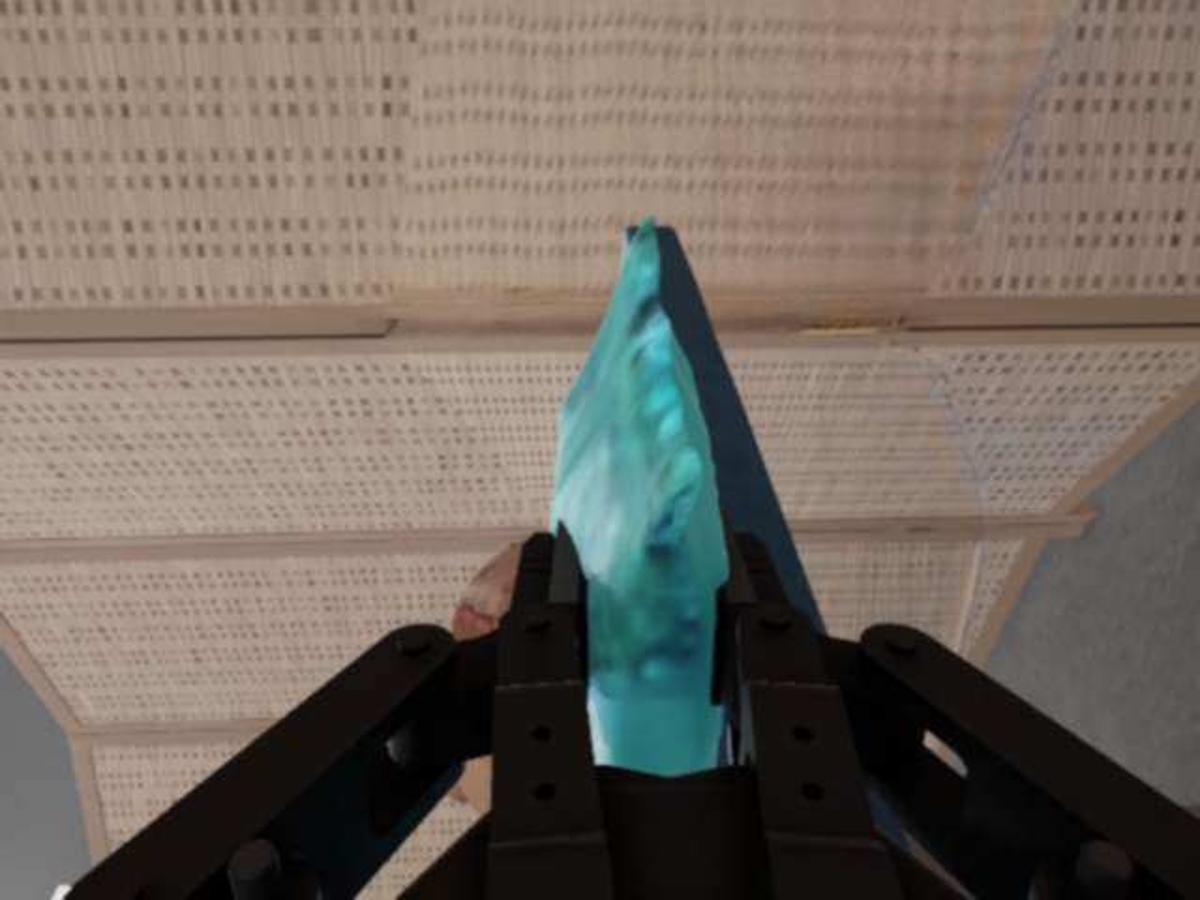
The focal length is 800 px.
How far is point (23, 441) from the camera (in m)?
0.94
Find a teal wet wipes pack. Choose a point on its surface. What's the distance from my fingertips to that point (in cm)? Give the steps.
Where the fingertips would meet: at (642, 564), depth: about 16.7 cm
Teal wet wipes pack: at (619, 419), depth: about 15.2 cm
Ahead = object depth - fingertip depth = 15.2 - 16.7 = -1.5 cm
Right of the fingertips: about -0.5 cm
Down from the fingertips: about -3.0 cm
Distance = sqrt(ahead^2 + right^2 + down^2) = sqrt((-1.5)^2 + (-0.5)^2 + (-3.0)^2) = 3.4 cm
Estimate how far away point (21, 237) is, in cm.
75.6
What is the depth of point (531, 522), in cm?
116.0
